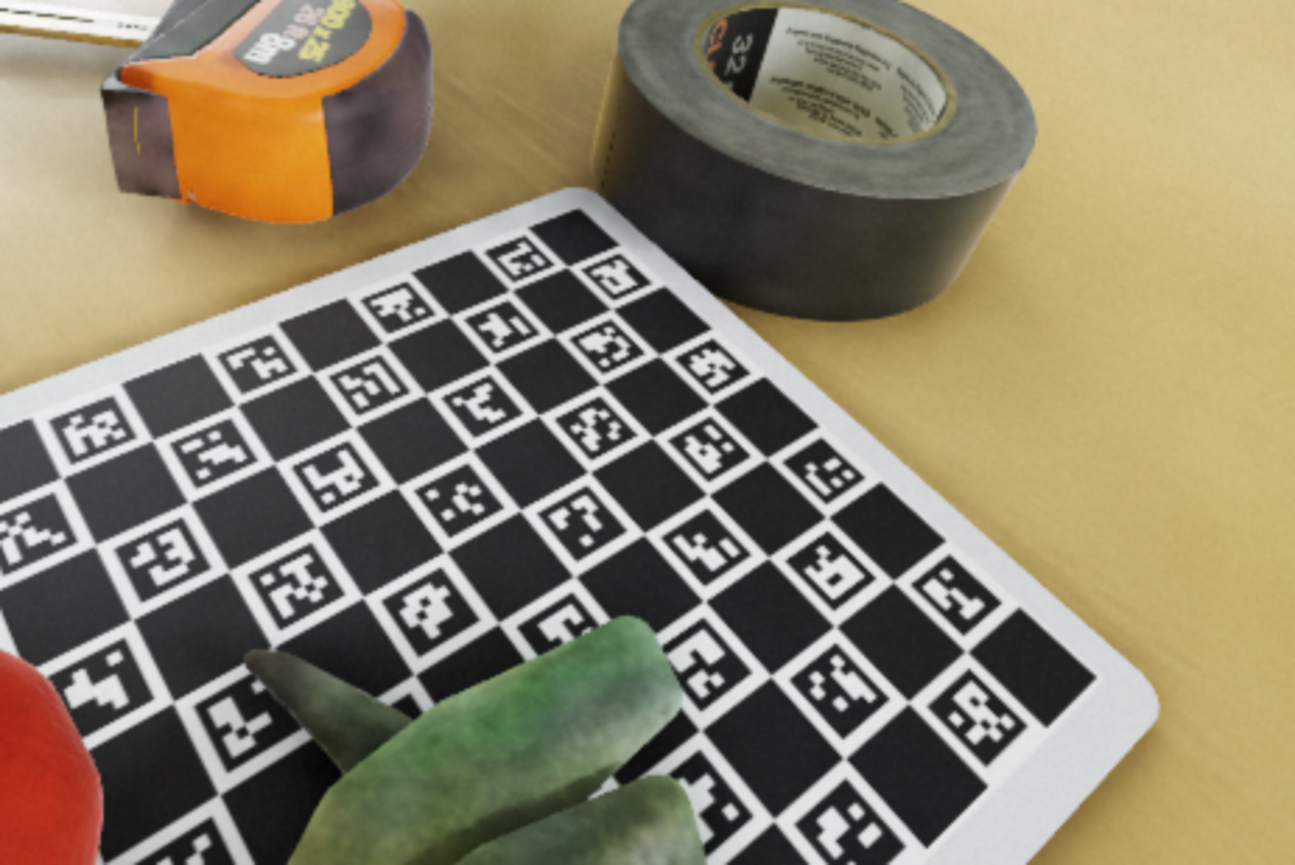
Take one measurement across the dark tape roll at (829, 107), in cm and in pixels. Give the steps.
Real size: about 11.4 cm
Edges: (604, 97), (1003, 196)
Size in pixels = sqrt((1003 - 604)^2 + (196 - 97)^2) = 411 px
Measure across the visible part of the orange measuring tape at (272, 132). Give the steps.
Real size: about 8.3 cm
Edges: (120, 64), (430, 124)
Size in pixels = sqrt((430 - 120)^2 + (124 - 64)^2) = 316 px
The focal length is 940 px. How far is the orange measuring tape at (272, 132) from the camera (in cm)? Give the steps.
Depth = focal length * real size / size in pixels = 940 * 8.3 / 316 = 24.7 cm
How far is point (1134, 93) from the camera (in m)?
0.392
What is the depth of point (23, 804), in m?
0.114
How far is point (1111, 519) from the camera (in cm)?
23.9
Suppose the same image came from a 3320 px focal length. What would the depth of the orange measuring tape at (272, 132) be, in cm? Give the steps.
Depth = focal length * real size / size in pixels = 3320 * 8.3 / 316 = 87.2 cm
